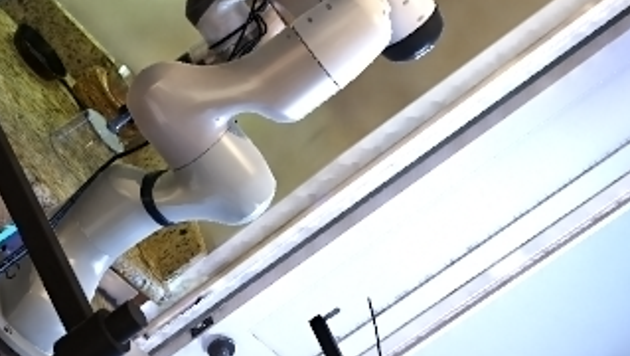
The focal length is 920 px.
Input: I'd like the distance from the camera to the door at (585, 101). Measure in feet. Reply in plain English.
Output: The door at (585, 101) appears at a camera distance of 6.2 feet.
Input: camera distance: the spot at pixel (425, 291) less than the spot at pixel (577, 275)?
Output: yes
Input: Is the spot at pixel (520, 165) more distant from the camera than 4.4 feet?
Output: yes
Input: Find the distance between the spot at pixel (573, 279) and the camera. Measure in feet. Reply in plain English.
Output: The photo places the spot at pixel (573, 279) at a depth of 10.6 feet.
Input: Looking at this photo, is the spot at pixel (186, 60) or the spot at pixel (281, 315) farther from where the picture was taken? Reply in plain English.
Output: Of the two, the spot at pixel (186, 60) and the spot at pixel (281, 315), the farther is the spot at pixel (281, 315).
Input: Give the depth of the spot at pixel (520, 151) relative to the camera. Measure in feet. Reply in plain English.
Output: Relative to the camera, the spot at pixel (520, 151) sits at a depth of 6.3 feet.
